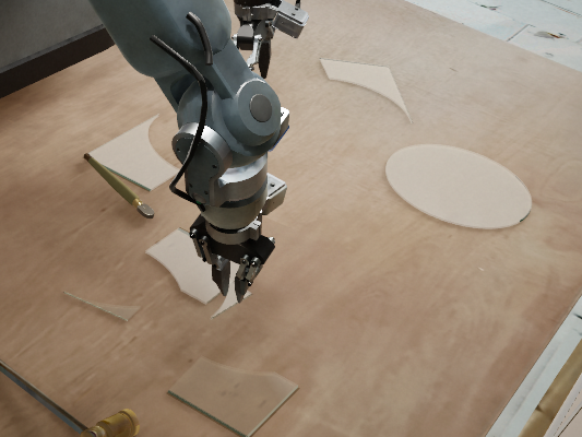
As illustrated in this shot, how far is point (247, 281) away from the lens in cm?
127.7

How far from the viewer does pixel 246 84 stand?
41.97 inches

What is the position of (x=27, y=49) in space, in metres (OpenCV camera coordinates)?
(-0.361, -0.231, 1.596)

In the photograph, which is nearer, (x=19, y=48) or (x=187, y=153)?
(x=187, y=153)

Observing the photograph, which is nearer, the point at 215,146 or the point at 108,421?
the point at 215,146

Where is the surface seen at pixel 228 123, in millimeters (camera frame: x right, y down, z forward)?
(-57, -86, 1063)

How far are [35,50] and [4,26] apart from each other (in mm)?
88

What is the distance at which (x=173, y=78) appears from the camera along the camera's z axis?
1089mm

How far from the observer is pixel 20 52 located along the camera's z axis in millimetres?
1584

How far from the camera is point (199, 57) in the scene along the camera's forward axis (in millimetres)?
1044

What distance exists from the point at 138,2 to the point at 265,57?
75.0 centimetres

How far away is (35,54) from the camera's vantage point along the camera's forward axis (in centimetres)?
161.9

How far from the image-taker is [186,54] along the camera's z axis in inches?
40.90

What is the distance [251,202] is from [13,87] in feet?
1.898

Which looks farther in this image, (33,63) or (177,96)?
(33,63)

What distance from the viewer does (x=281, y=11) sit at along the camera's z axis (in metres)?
1.647

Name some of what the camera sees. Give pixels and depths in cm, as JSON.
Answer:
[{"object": "clear glass circle", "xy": [447, 178], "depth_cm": 175.6}, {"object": "clear glass offcut", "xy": [228, 406], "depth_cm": 125.2}, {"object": "small clear glass triangle", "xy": [230, 299], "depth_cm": 134.0}, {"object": "green glass cutter", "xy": [105, 174], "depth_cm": 156.5}]

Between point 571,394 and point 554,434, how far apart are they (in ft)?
0.341
